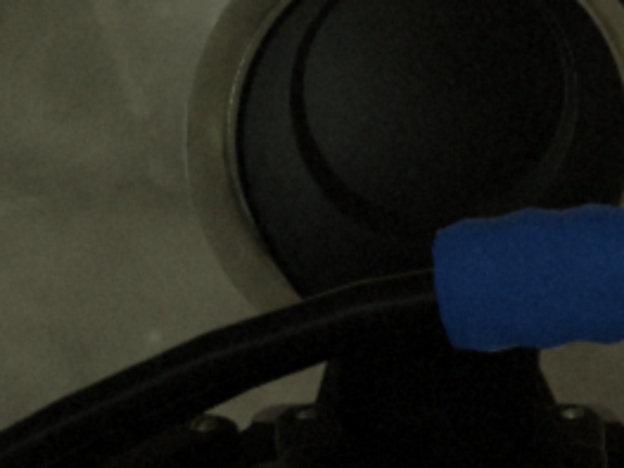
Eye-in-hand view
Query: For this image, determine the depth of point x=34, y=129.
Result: The depth is 42.3 centimetres.
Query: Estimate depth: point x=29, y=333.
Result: Maybe 44.1 centimetres.
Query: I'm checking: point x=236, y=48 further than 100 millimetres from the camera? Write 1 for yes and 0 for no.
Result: 1
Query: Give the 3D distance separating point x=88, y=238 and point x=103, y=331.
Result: I'd say 4.9 centimetres.
